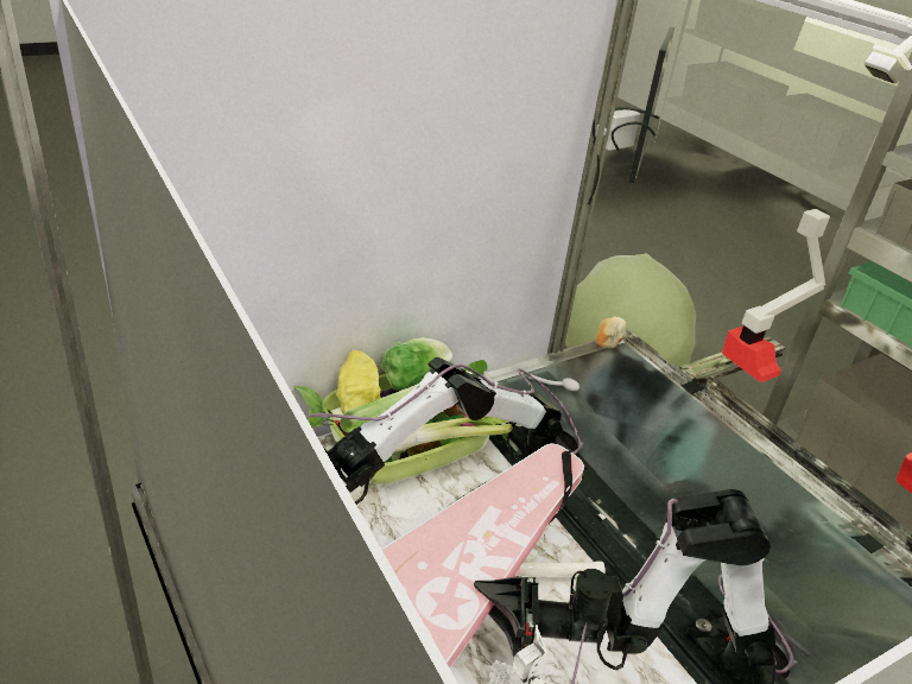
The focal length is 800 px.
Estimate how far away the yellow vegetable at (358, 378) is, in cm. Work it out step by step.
True span ≈ 8.7 cm
Edges: (338, 384), (377, 373)
Apparent span = √((377 − 338)² + (384 − 373)²) = 41 px
Depth = focal length × true span ÷ apparent span = 800 × 8.7 ÷ 41 = 169.8 cm
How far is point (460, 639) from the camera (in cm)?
123.3
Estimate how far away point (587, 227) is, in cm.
193.1
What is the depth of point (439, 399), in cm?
144.7
